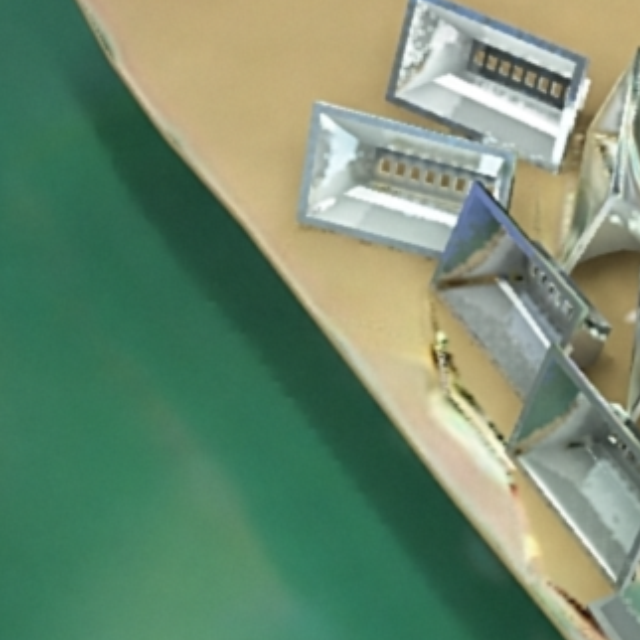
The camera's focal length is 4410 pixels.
does the camera sit more than 20 inches from the silver rectangular tray near (350, 167)
=> Yes.
does the camera sit more than 20 inches from the surface at (386, 378)
=> Yes.
does the camera sit more than 100 inches from the surface at (440, 442)
=> No.
